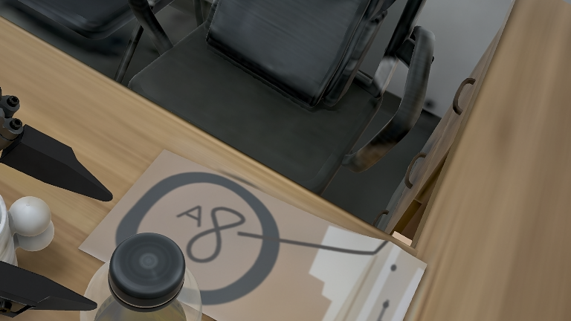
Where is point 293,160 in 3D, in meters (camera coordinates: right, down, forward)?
(0.016, -0.001, 1.160)

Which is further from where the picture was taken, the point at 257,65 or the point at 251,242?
the point at 257,65

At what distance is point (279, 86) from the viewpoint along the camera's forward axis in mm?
1259

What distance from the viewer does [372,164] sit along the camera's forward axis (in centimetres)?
115.2

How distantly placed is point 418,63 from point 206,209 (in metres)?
0.687

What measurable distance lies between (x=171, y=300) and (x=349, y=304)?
311mm

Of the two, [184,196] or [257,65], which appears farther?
[257,65]

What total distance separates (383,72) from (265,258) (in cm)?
81.7

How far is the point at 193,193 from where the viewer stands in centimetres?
62.8

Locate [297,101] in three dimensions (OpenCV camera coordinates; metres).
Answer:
(0.028, -0.133, 1.278)

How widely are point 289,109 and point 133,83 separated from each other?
1.108ft

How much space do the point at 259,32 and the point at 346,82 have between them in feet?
0.715

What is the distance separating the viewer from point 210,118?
1.178 meters

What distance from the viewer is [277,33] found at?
1221mm

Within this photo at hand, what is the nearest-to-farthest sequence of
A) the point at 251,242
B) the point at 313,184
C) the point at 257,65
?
1. the point at 251,242
2. the point at 313,184
3. the point at 257,65

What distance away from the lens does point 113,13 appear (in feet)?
4.529

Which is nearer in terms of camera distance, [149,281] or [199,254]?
[149,281]

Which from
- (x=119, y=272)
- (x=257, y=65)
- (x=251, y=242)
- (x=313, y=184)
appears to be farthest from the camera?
(x=257, y=65)

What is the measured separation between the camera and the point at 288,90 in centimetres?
125.3

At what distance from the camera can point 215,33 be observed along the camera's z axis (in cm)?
128.1

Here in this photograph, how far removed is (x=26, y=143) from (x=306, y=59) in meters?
0.972

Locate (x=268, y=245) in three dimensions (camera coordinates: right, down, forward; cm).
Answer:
(-1.9, 9.1, 60.7)

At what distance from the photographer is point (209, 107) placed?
3.931 ft
